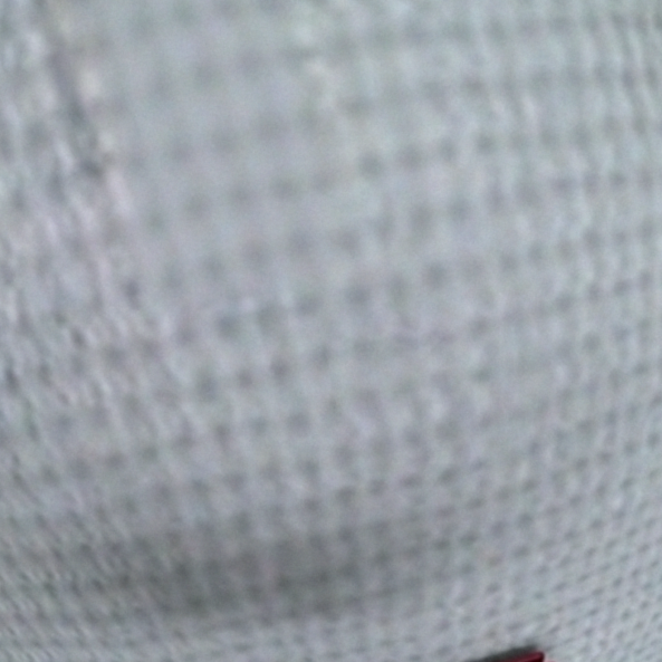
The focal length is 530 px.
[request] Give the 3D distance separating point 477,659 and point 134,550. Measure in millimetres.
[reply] Just about 113 mm.
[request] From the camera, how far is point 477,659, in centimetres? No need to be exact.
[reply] Close to 14 cm.
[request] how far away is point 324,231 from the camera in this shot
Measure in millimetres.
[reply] 96 mm from the camera.
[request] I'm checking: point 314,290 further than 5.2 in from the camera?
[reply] No
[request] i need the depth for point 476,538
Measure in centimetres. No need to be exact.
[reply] Approximately 13 cm.
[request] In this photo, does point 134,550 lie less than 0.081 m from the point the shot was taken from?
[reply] No
